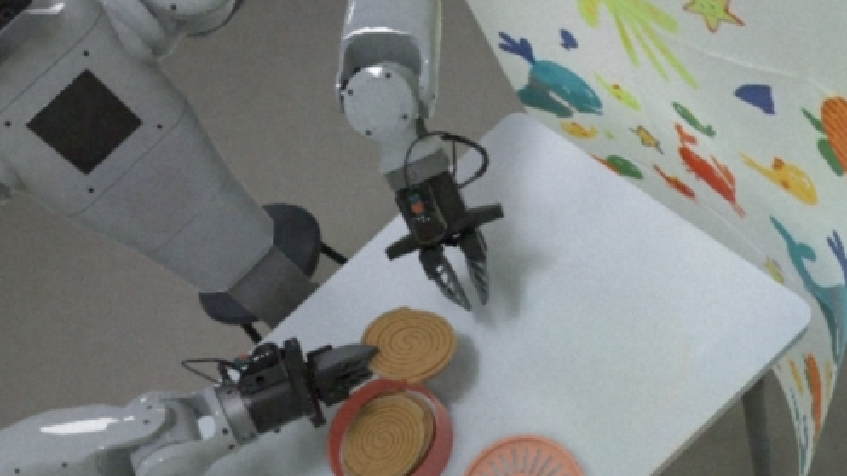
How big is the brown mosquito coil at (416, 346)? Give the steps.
Physical size ≈ 11.8 cm
Edges: (363, 334), (453, 355)
Size in the image = √((453 - 363)² + (355 - 334)²) = 92 px
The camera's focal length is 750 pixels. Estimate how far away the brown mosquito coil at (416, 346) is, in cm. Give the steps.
Distance = focal length × physical size / size in the image = 750 × 11.8 / 92 = 96.2 cm
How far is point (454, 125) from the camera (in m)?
2.317
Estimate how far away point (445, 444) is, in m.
0.928
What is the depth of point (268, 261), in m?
1.126
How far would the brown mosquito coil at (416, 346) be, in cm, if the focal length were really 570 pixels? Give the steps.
Distance = focal length × physical size / size in the image = 570 × 11.8 / 92 = 73.1 cm
